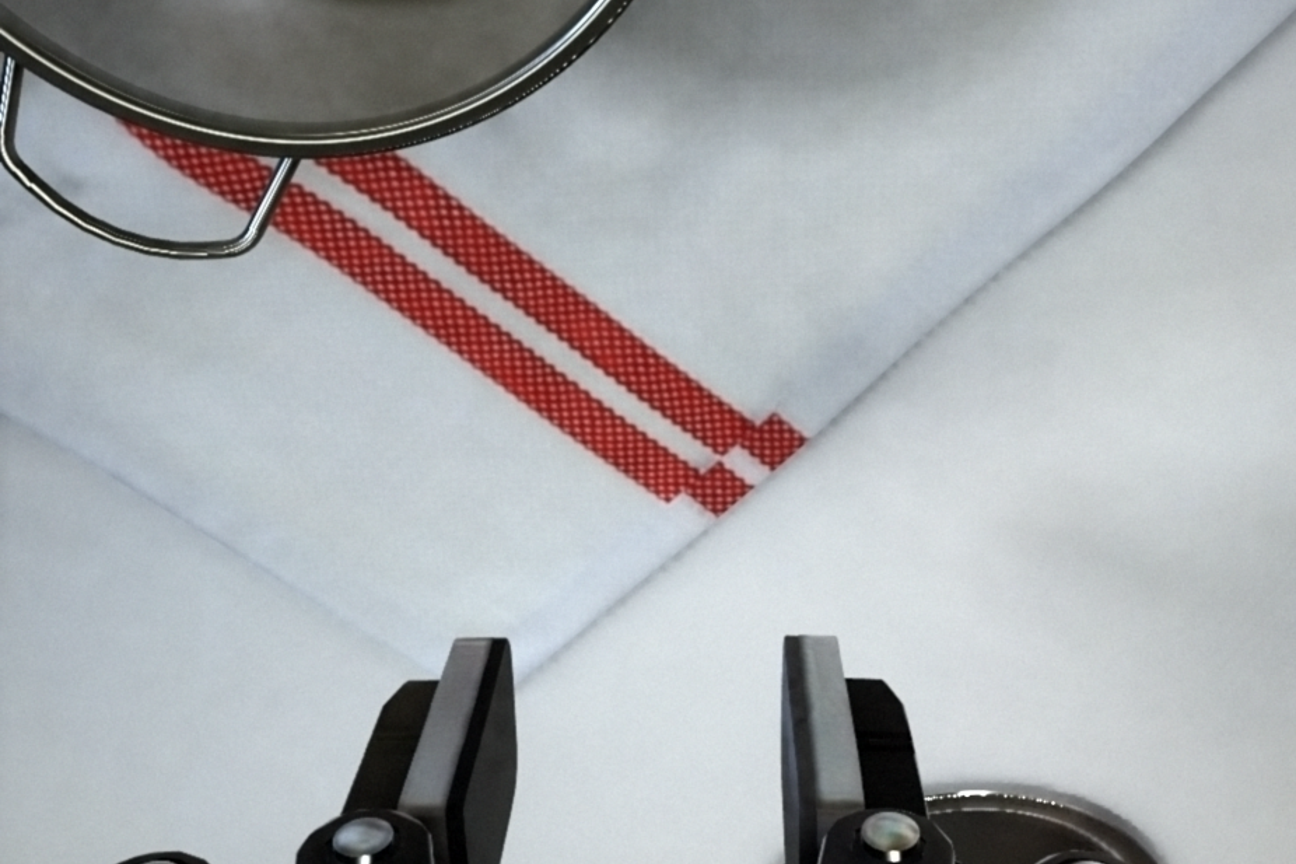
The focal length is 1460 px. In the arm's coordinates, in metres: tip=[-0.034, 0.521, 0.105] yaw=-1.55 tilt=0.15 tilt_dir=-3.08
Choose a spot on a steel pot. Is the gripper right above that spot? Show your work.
Steel pot: pixel (351, 72)
Spot straight below the gripper: (666, 361)
Error right in the picture ≈ -0.037 m
Error up in the picture ≈ 0.067 m
Picture right, in the arm's axes = (cos(yaw), sin(yaw)) = (cos(-1.55), sin(-1.55)) = (0.021, -1.000)
Picture up, in the arm's axes = (-sin(yaw), cos(yaw)) = (1.000, 0.021)
Move = error right × picture right + error up × picture up = -0.037 × (0.021, -1.000) + 0.067 × (1.000, 0.021) = (0.066, 0.038) m
New position = tip + move = (-0.034, 0.521) + (0.066, 0.038) = (0.032, 0.559) m
Length of the move = √(0.066² + 0.038²) = 0.076 m
Lined up (within 0.02 m)? 0.076 ≥ 0.02, so no
